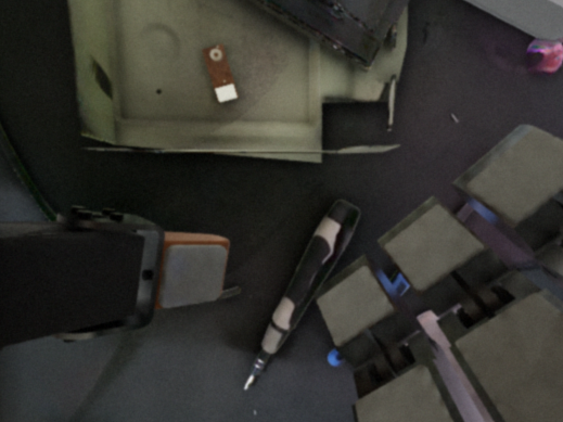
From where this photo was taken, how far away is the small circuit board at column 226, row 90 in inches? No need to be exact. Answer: 7
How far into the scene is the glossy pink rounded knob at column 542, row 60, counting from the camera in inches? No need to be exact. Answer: 7
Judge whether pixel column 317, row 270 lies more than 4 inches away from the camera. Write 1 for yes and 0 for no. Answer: 1
